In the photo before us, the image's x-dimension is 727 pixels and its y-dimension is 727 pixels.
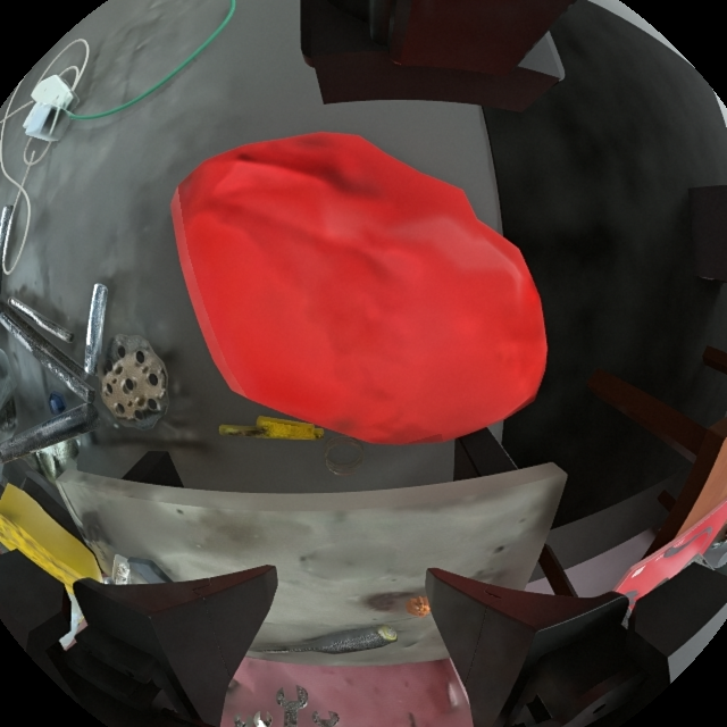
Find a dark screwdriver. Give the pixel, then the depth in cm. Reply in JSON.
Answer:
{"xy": [347, 638], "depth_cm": 24.5}

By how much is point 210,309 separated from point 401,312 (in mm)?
148

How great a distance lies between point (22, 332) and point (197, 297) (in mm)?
406

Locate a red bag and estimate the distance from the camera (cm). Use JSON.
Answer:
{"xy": [347, 249], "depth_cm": 19.3}

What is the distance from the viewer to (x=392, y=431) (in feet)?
0.80

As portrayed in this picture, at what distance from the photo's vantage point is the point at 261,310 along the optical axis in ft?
0.67

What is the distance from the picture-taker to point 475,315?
0.21 meters

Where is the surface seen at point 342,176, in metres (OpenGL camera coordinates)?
(-0.015, 0.136, -0.194)

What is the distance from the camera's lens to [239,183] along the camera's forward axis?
0.18 m

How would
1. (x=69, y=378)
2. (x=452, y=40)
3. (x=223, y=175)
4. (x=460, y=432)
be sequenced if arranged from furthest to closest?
(x=69, y=378), (x=460, y=432), (x=223, y=175), (x=452, y=40)

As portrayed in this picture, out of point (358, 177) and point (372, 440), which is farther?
point (372, 440)

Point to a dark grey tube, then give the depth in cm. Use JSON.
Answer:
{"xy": [63, 423], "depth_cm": 25.2}

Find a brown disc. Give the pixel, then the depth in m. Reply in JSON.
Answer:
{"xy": [136, 384], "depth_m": 0.291}

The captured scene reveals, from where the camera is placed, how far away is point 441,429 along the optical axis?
23.9 centimetres

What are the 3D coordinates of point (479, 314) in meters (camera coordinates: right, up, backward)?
(0.087, 0.037, -0.214)

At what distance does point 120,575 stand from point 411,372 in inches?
16.42

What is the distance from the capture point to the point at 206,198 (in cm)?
18.7

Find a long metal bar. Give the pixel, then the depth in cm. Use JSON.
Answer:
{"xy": [26, 335], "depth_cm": 27.1}

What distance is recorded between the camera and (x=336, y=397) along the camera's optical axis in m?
0.22

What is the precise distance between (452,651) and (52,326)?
527 mm

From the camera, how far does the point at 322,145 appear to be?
194 millimetres

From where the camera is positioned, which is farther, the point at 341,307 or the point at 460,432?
the point at 460,432
